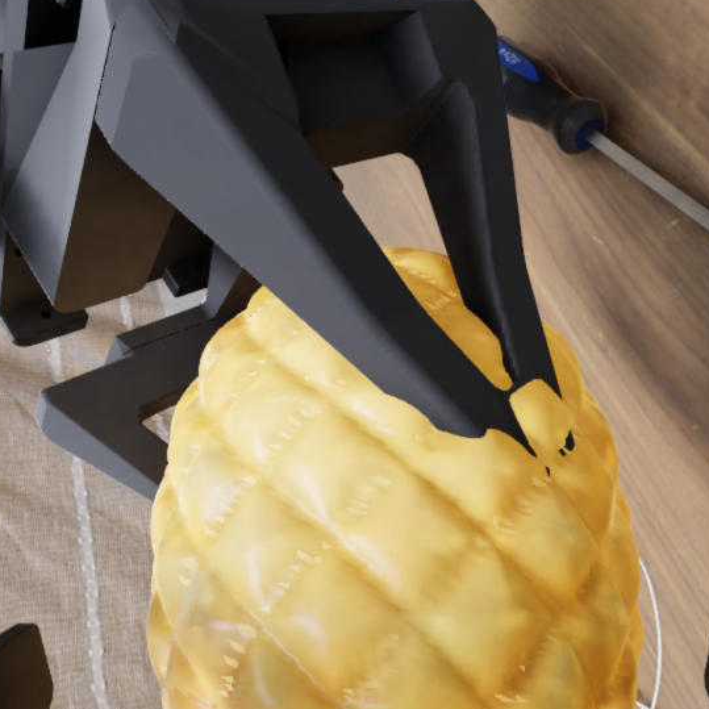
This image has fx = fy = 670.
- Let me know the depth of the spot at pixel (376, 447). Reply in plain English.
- The spot at pixel (376, 447) lies at roughly 9.0 cm from the camera.
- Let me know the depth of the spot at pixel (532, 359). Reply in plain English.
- The spot at pixel (532, 359) lies at roughly 10.2 cm from the camera.
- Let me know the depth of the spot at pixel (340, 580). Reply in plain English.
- The spot at pixel (340, 580) lies at roughly 8.3 cm from the camera.
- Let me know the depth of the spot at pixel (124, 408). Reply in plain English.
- The spot at pixel (124, 408) lies at roughly 15.5 cm from the camera.
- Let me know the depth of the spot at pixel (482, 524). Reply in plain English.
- The spot at pixel (482, 524) lies at roughly 8.8 cm from the camera.
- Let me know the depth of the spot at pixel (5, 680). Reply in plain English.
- The spot at pixel (5, 680) lies at roughly 8.9 cm from the camera.
